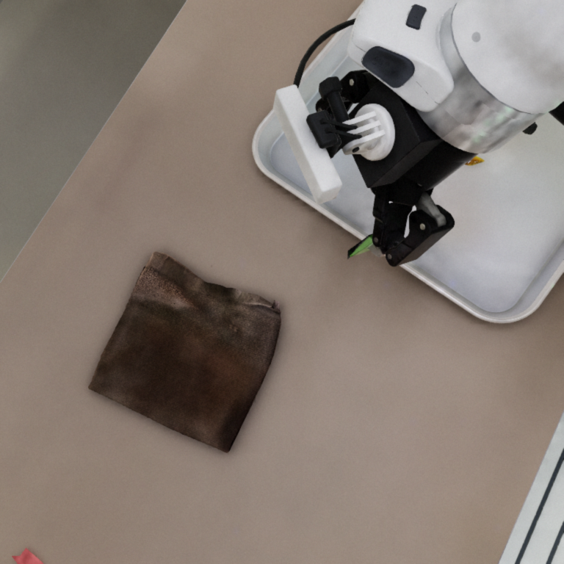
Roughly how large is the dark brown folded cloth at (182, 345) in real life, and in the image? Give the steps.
Real span ~ 17.0 cm
Edges: (121, 317), (262, 382)
Span in pixels = sqrt((262 - 121)**2 + (382 - 317)**2) = 155 px
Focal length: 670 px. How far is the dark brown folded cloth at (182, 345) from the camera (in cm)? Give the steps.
Distance from the camera = focal length * real span / span in pixels = 670 * 17.0 / 155 = 73.5 cm
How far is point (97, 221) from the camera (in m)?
0.770
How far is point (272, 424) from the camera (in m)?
0.685
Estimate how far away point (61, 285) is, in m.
0.751
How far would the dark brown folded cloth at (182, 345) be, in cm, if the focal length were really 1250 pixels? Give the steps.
Distance from the camera = focal length * real span / span in pixels = 1250 * 17.0 / 155 = 137.1 cm
